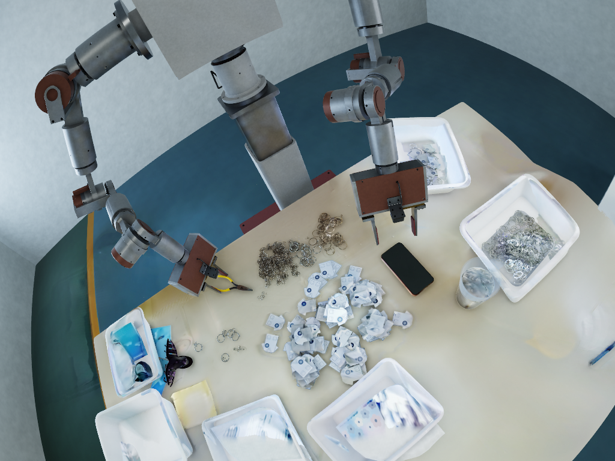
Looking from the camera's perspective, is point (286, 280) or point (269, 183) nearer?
point (286, 280)

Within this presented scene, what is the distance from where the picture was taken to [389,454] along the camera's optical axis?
0.462 meters

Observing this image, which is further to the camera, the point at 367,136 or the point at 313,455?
the point at 367,136

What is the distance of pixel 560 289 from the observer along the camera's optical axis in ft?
1.867

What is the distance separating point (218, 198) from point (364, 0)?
1804 millimetres

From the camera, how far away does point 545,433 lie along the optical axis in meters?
0.402

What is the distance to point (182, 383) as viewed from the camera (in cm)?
70.8

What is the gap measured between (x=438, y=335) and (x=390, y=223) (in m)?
0.345

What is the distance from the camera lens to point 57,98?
0.416 metres

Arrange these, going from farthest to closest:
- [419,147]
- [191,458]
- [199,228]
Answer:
[199,228]
[419,147]
[191,458]

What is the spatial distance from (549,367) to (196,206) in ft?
7.498

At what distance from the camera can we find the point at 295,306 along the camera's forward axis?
761 millimetres

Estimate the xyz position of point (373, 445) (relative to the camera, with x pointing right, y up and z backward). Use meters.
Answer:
(0.139, -0.450, -0.481)

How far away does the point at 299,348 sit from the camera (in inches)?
26.63

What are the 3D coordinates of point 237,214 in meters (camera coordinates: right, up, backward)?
(-0.489, 0.111, -1.993)

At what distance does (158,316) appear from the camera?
2.785 ft

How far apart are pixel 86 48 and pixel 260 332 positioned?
83.0 cm

